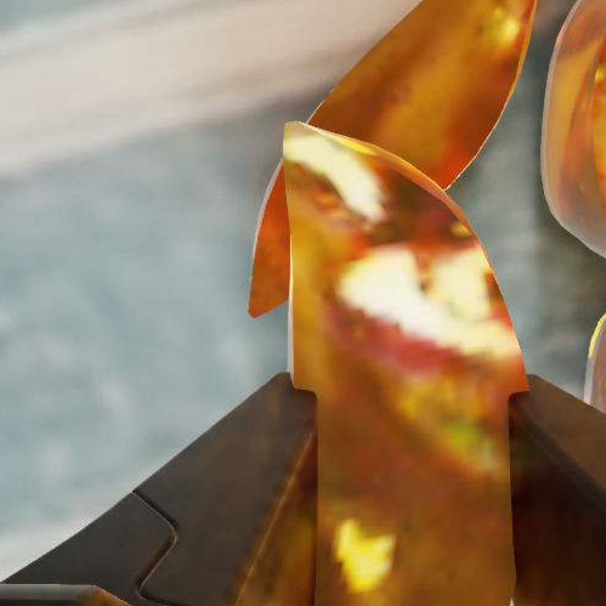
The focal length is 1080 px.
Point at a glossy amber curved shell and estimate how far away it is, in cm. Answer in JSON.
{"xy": [390, 490], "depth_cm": 9.7}
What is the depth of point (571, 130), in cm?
15.0
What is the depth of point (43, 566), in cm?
6.5
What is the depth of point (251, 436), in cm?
8.8
